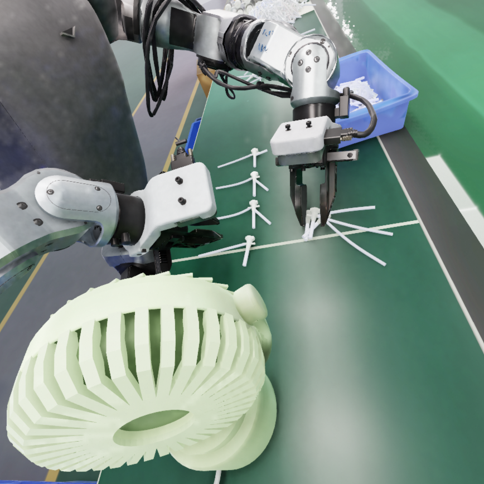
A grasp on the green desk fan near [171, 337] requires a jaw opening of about 4.5 inches.
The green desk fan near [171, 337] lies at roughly 4.5 inches from the camera.
